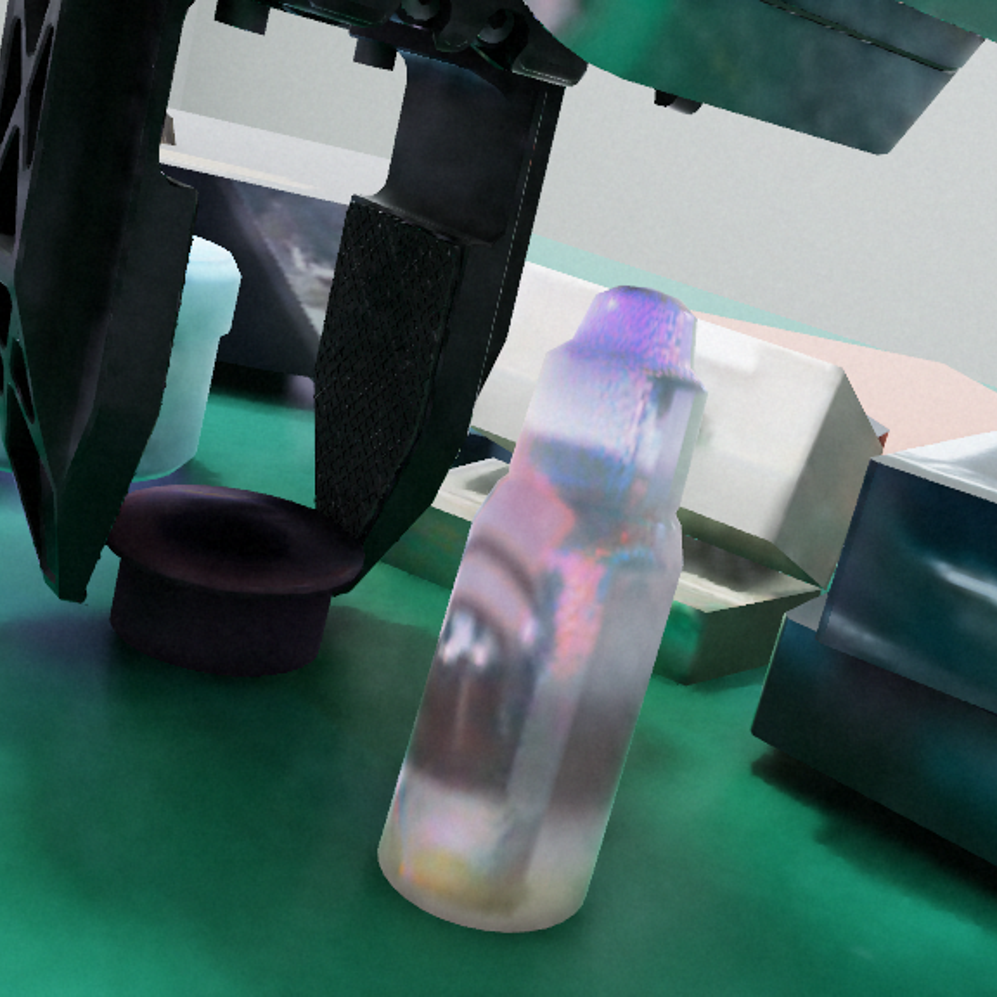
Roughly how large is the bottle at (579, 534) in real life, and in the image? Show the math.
Actual span ≈ 6.4 cm
Edge pixels: (467, 925), (651, 287)
Span in pixels = √((651 - 467)² + (925 - 287)²) = 664 px
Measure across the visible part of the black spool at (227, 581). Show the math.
Actual span ≈ 2.6 cm
Edge pixels: (121, 558), (330, 604)
Span in pixels = √((330 - 121)² + (604 - 558)²) = 214 px
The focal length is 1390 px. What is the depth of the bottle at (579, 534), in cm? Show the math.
Distance = focal length · actual span / span in pixels = 1390 · 6.4 / 664 = 13.4 cm
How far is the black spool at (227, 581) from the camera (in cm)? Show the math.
Distance = focal length · actual span / span in pixels = 1390 · 2.6 / 214 = 16.9 cm
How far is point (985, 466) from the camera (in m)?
0.18
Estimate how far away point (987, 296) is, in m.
1.44
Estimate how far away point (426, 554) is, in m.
0.22
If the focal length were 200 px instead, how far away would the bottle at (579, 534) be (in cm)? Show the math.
Distance = focal length · actual span / span in pixels = 200 · 6.4 / 664 = 1.9 cm
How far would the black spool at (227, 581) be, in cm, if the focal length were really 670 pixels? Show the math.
Distance = focal length · actual span / span in pixels = 670 · 2.6 / 214 = 8.1 cm
